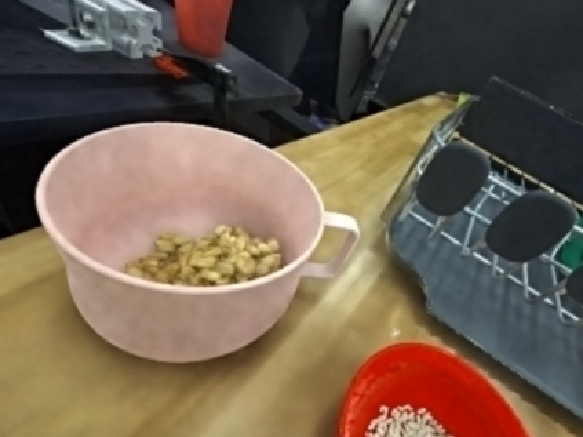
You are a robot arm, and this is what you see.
How far back from the lens is the spot at pixel <512, 91>, in cm?
=> 38.6
Tell me if the pink bowl seen at <115, 189> is farther away than the dish rack seen at <448, 239>.
=> Nope
Work out how far the red cup seen at <200, 4> is from the spot at pixel <106, 171>. (in cm)
=> 34.2
How far away does the spot at pixel <411, 273> sit from the point where this was shot, in cm?
=> 24.4
What's the length of the vector from the spot at pixel <512, 91> to the pink bowl seen at <115, 189>, in cm?
=> 49.0
How far from the camera would you say the spot at pixel <124, 177> is, in cm?
=> 19.7
